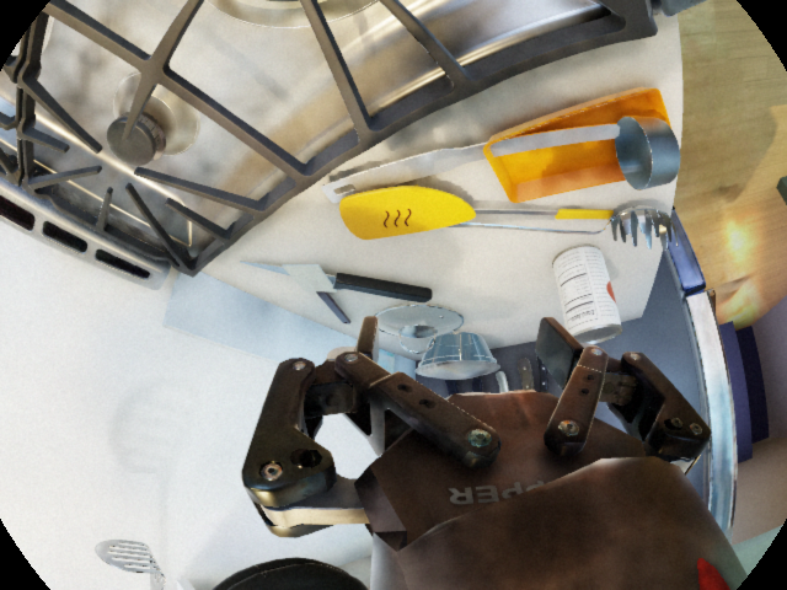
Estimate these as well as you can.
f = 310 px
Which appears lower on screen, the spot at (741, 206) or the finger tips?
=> The finger tips
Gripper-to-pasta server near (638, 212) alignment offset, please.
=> Right: 21.7 cm; up: 6.9 cm
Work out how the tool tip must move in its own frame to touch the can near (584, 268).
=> Right: 19.5 cm; down: 1.1 cm; forward: 17.3 cm
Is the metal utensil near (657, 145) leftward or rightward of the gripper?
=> Right
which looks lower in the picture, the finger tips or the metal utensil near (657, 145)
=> The finger tips
